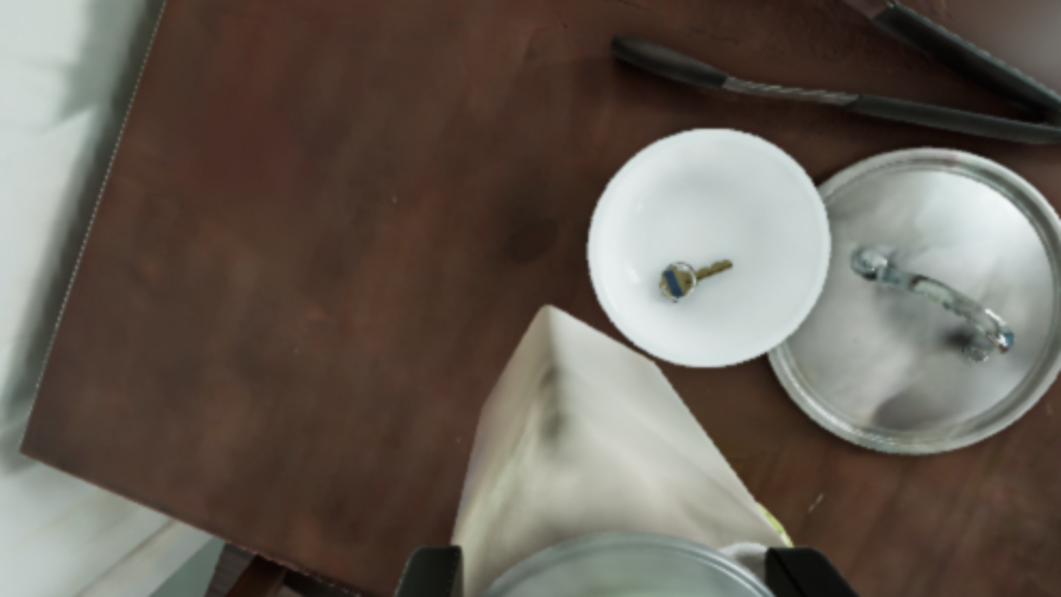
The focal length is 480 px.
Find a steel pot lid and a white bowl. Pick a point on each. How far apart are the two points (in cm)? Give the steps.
Steel pot lid: pixel (967, 348), depth ≈ 29.0 cm
White bowl: pixel (774, 256), depth ≈ 29.3 cm
Offset in the image plane ≈ 12.9 cm
Depth offset = 29.3 - 29.0 = 0.3 cm
Total distance = sqrt(offset in the image plane^2 + depth offset^2) = sqrt(12.9^2 + 0.3^2) = 12.9 cm
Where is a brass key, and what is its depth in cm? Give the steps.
Pixel: (684, 286)
Edge pixels: (661, 289), (717, 262)
Size in the image = sqrt((717 - 661)^2 + (289 - 262)^2) = 62 px
Physical size ≈ 3.9 cm
Depth = focal length * physical size / size in the image = 480 * 3.9 / 62 = 30.2 cm
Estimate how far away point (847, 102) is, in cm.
28.1
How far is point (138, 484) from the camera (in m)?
0.335
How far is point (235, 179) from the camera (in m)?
0.317
